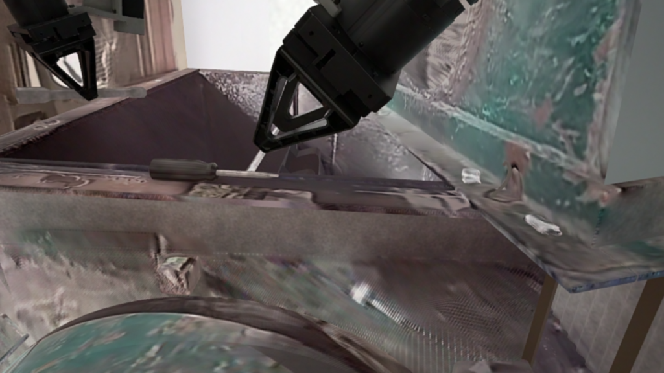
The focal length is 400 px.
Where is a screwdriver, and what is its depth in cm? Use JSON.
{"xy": [195, 174], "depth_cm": 35.9}
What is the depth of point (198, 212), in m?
0.39
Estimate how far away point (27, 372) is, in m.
0.30
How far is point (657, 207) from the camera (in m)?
0.27
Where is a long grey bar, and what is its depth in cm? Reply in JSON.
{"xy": [23, 94], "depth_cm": 46.4}
